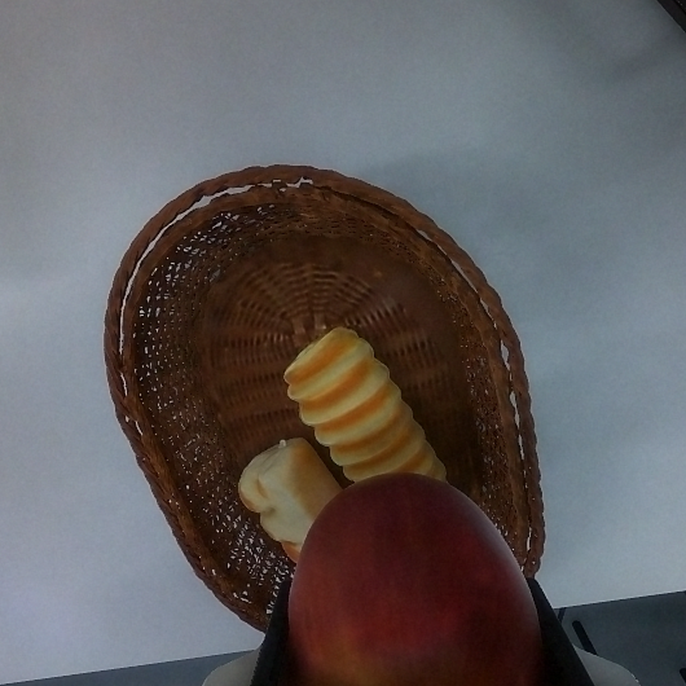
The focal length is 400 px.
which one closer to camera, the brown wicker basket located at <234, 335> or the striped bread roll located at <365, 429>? The striped bread roll
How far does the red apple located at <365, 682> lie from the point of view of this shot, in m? ~0.09 metres
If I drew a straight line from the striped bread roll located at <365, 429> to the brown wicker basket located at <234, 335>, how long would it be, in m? ~0.12 metres
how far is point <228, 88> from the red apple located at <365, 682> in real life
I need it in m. ~0.29 metres
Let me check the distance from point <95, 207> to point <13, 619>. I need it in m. ~0.50 metres
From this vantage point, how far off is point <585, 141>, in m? ~0.22 metres
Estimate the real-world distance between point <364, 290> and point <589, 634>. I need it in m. ~1.70 metres
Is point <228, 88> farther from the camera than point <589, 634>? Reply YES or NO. NO
